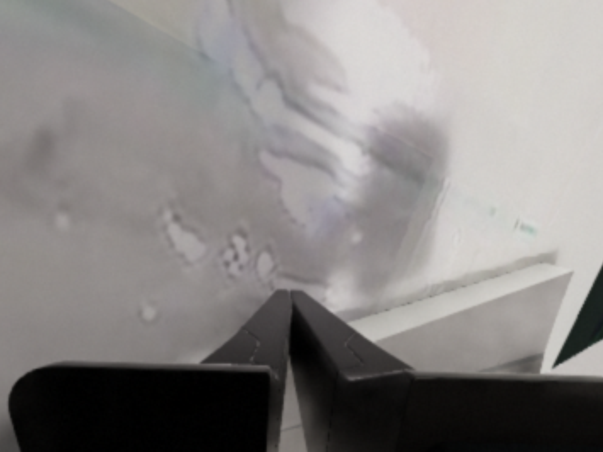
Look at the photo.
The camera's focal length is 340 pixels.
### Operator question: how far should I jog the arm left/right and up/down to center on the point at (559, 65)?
0.133 m to the right, 0.083 m up

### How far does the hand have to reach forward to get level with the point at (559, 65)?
0.083 m

